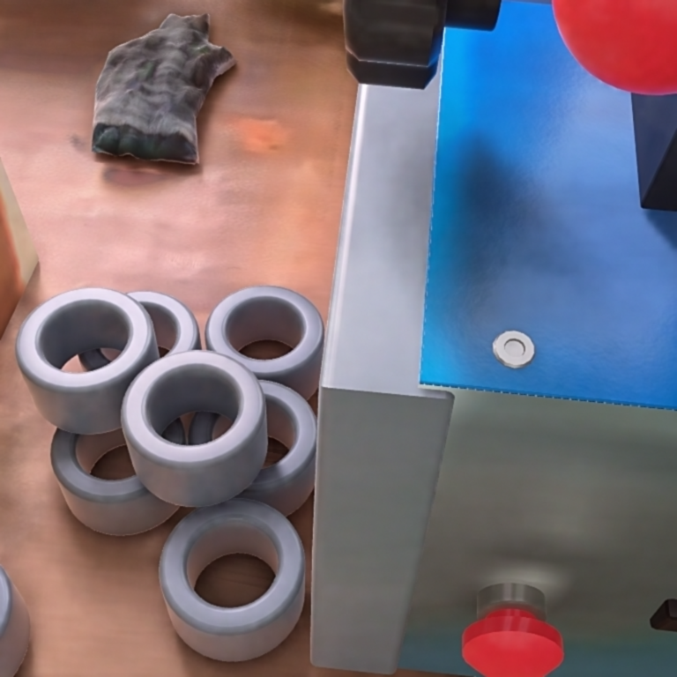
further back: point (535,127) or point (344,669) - Point (344,669)
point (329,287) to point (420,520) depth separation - 23 cm
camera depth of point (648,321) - 25 cm
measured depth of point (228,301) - 45 cm
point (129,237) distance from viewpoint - 53 cm
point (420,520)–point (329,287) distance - 25 cm
